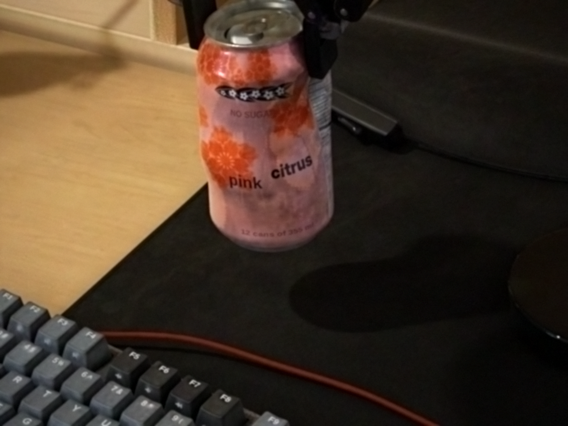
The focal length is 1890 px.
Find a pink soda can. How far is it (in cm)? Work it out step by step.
Pixel: (262, 207)
Edge pixels: (199, 127), (330, 123)
Span in pixels = √((330 - 199)² + (127 - 123)²) = 131 px
Actual span ≈ 6.8 cm
Distance from the camera = focal length · actual span / span in pixels = 1890 · 6.8 / 131 = 98.1 cm
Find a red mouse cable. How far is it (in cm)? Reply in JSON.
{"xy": [380, 400], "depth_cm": 95.9}
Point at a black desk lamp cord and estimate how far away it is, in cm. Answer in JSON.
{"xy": [429, 145], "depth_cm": 116.3}
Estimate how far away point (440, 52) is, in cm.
121.5
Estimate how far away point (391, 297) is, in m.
1.043
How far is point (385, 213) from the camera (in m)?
1.115
